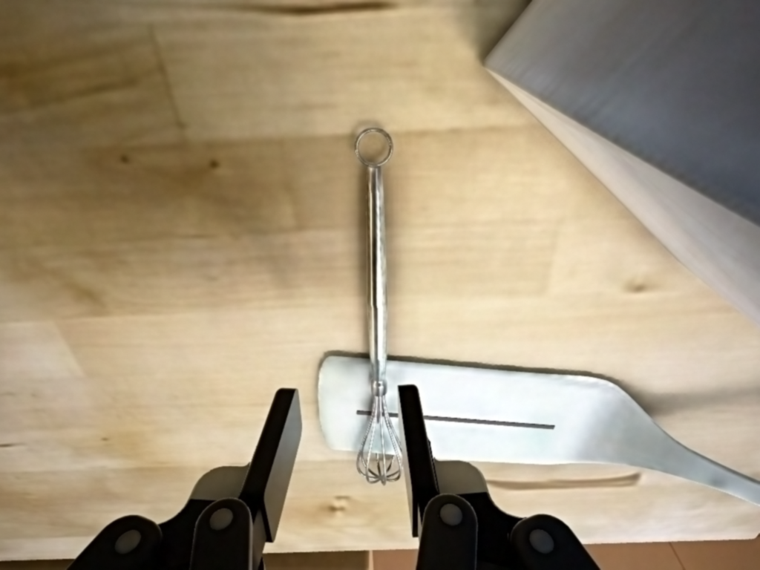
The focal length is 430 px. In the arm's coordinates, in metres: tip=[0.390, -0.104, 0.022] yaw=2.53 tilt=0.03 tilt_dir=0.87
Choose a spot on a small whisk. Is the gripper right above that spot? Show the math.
Small whisk: at (377, 362)
Going straight down, the gripper lands at: (355, 324)
Offset right in the image ≈ 0.010 m
Offset up in the image ≈ -0.013 m
Image right, in the arm's axes = (cos(yaw), sin(yaw)) = (cos(2.53), sin(2.53)) = (-0.819, 0.574)
Image up, in the arm's axes = (-sin(yaw), cos(yaw)) = (-0.574, -0.819)
Move = offset right × image right + offset up × image up = 0.010 × (-0.819, 0.574) + (-0.013) × (-0.574, -0.819) = (-0.001, 0.016) m
Target = tip + move = (0.390, -0.104) + (-0.001, 0.016) = (0.389, -0.088) m
Distance to move = √((-0.001)² + 0.016²) = 0.016 m
Lined up (within 0.02 m)? 0.016 < 0.02, so yes
